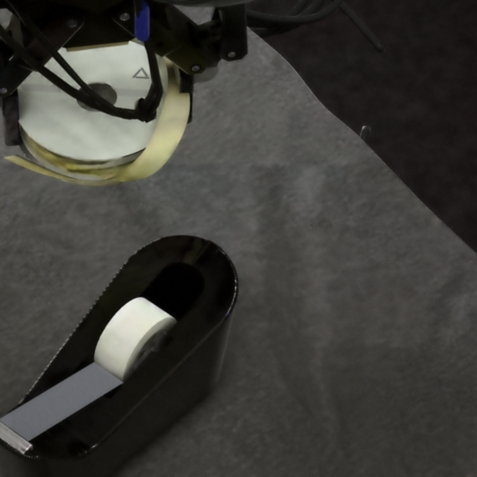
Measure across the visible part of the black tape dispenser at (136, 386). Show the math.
Real size ≈ 7.1 cm
Edge pixels: (75, 328), (174, 423)
Size in pixels = sqrt((174 - 75)^2 + (423 - 328)^2) = 137 px
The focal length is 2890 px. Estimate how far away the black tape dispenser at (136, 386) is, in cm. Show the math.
Depth = focal length * real size / size in pixels = 2890 * 7.1 / 137 = 149.8 cm
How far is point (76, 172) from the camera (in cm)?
141.1
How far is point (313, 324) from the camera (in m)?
1.490
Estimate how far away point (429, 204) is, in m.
2.487
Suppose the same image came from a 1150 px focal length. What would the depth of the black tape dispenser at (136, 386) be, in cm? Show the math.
Depth = focal length * real size / size in pixels = 1150 * 7.1 / 137 = 59.6 cm
